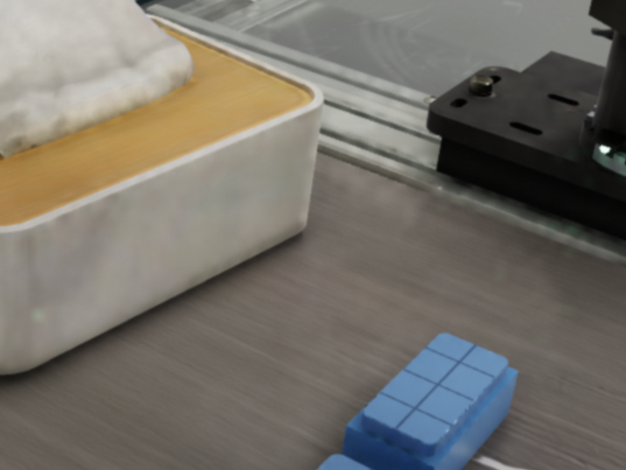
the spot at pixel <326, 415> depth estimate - 434 mm
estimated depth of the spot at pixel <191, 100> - 501 mm
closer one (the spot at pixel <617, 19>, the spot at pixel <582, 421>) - The spot at pixel <582, 421>
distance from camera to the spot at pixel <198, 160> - 457 mm
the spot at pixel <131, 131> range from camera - 474 mm
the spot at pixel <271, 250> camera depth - 524 mm
